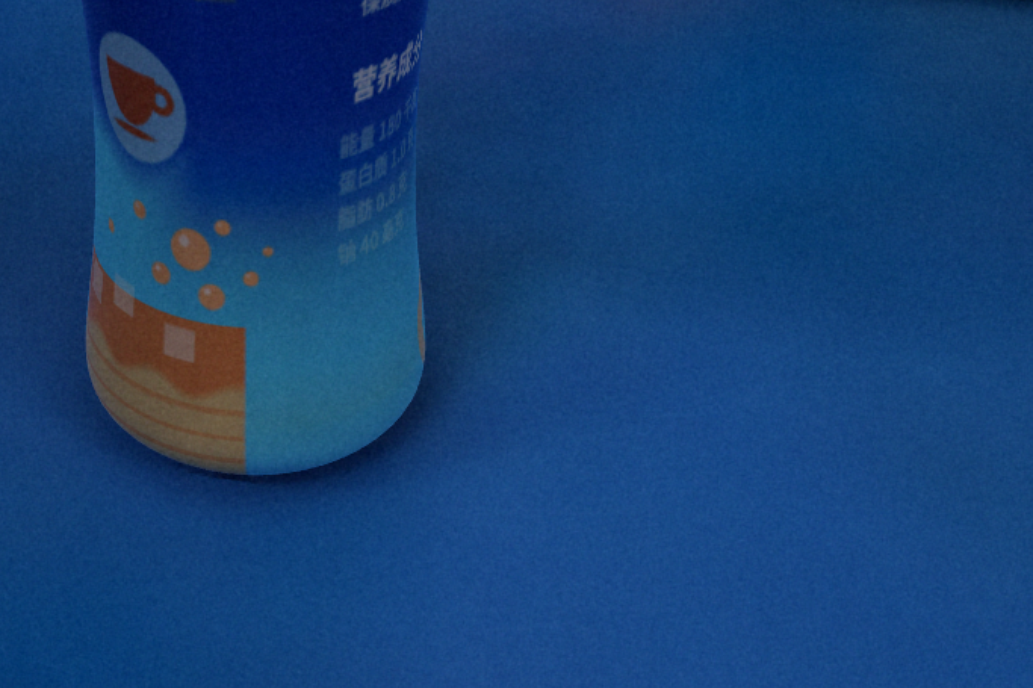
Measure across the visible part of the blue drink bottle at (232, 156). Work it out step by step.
Real span: about 5.2 cm
Edge pixels: (95, 156), (415, 156)
Apparent span = 415 - 95 = 320 px
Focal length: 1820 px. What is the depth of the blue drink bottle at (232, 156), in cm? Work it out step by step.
Distance = focal length * real span / apparent span = 1820 * 5.2 / 320 = 29.6 cm
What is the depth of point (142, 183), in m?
0.288
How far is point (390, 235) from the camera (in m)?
0.301
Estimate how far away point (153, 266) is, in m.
0.296
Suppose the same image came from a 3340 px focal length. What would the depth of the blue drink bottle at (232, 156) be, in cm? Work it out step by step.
Distance = focal length * real span / apparent span = 3340 * 5.2 / 320 = 54.3 cm
